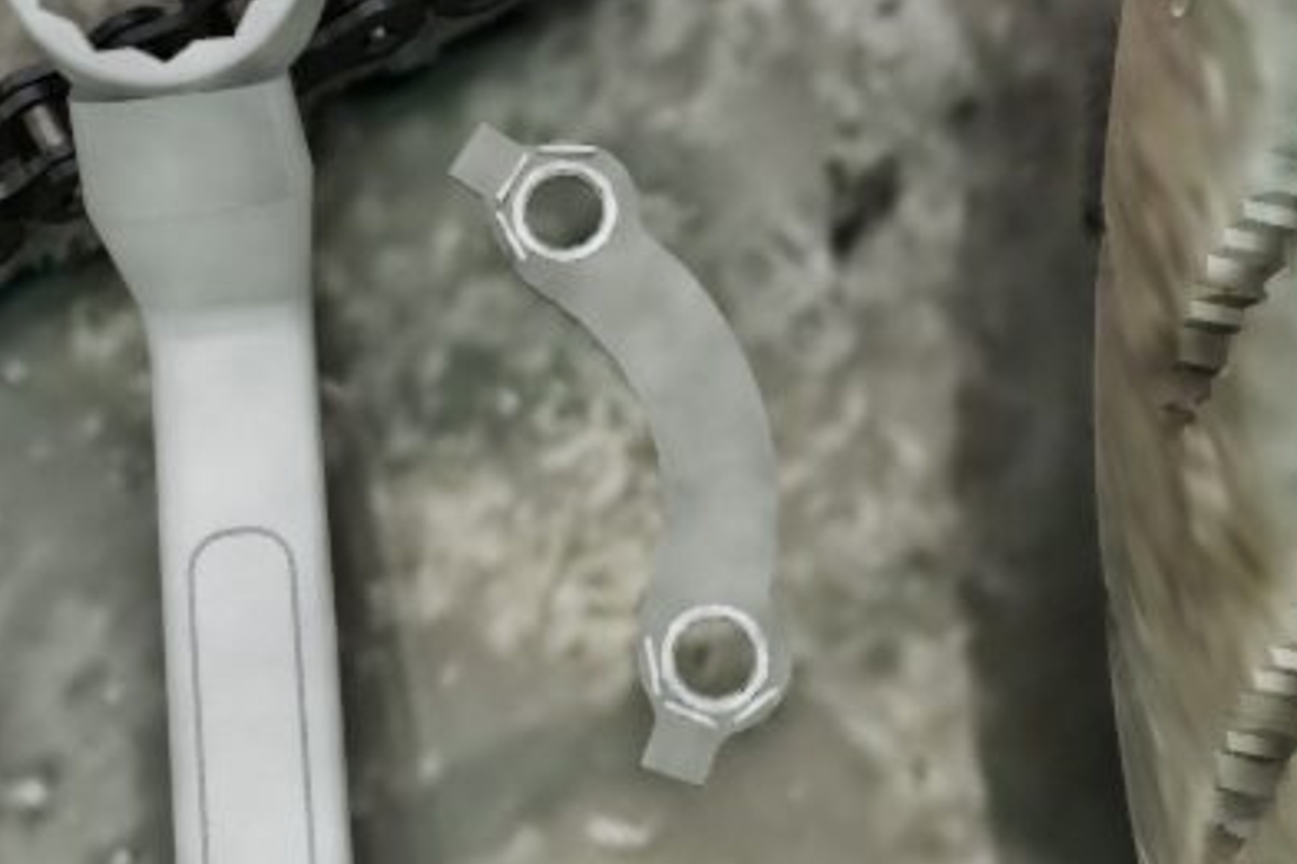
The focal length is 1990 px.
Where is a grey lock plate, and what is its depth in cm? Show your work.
Pixel: (679, 322)
Opposite edges: (556, 139), (749, 727)
Span in pixels = sqrt((749 - 556)^2 + (727 - 139)^2) = 619 px
True span: about 8.6 cm
Depth = focal length * true span / span in pixels = 1990 * 8.6 / 619 = 27.6 cm
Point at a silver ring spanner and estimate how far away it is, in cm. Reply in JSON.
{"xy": [249, 468], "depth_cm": 26.6}
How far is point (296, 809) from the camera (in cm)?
25.5
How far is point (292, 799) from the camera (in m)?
0.255
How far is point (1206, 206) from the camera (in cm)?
18.6
